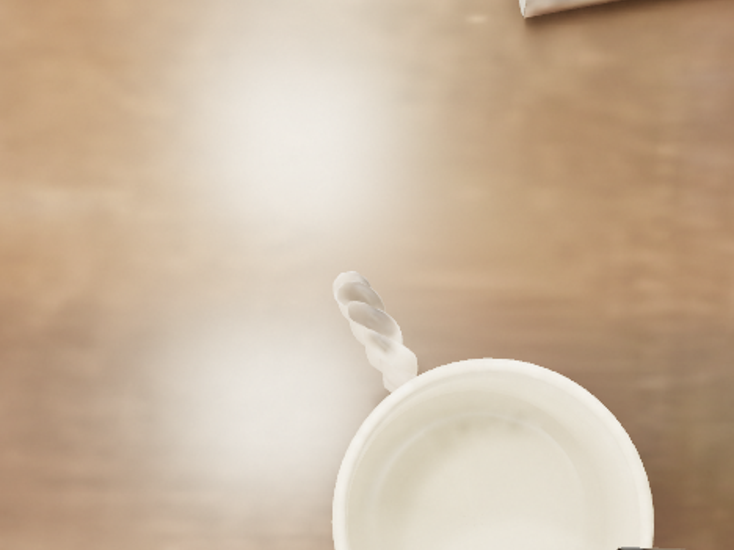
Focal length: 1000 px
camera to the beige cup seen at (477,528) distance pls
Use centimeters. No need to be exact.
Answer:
about 32 centimeters
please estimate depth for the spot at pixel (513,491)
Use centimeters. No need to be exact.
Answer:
about 32 centimeters
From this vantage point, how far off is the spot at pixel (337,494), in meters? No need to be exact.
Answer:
about 0.24 meters
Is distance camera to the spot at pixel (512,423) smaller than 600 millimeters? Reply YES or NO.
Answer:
YES
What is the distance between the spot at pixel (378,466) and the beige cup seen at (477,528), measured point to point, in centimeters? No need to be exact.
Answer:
about 4 centimeters
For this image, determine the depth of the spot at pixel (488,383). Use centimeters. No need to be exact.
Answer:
about 29 centimeters
